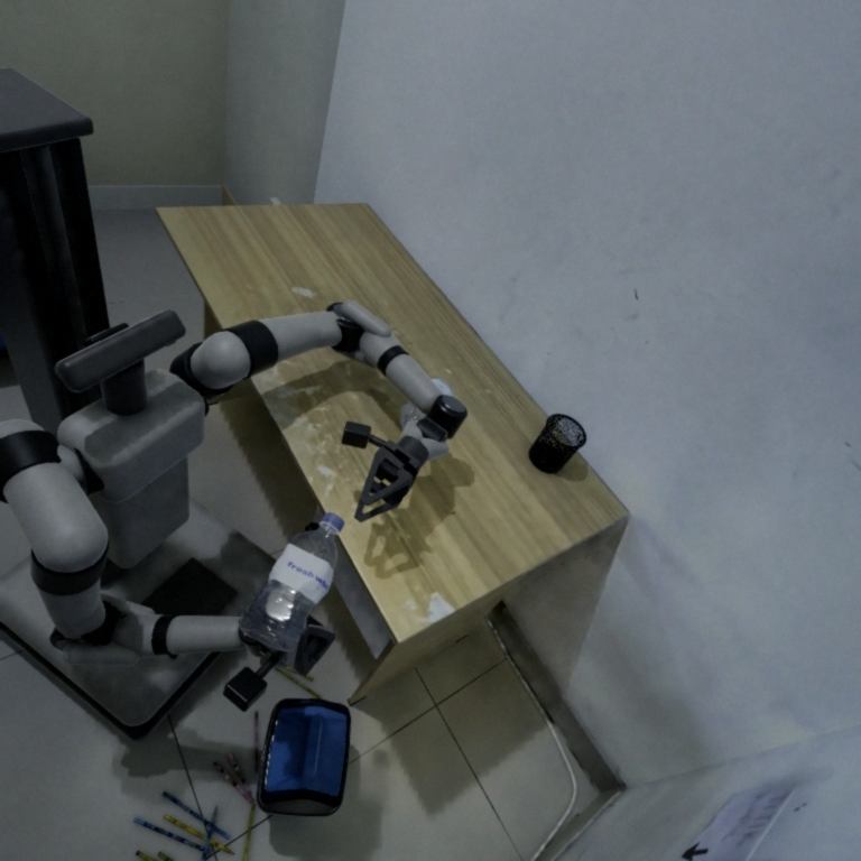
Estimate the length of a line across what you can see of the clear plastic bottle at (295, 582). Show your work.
Actual span: about 7.5 cm
Edge pixels: (272, 569), (321, 598)
Span in the image = sqrt((321 - 272)^2 + (598 - 569)^2) = 57 px
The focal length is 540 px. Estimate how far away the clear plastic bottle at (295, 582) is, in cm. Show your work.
Depth = focal length * actual span / span in the image = 540 * 7.5 / 57 = 71.1 cm
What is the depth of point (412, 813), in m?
1.33
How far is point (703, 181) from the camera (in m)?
0.89
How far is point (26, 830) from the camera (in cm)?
110.6
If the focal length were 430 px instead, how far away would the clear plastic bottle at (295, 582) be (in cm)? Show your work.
Depth = focal length * actual span / span in the image = 430 * 7.5 / 57 = 56.6 cm
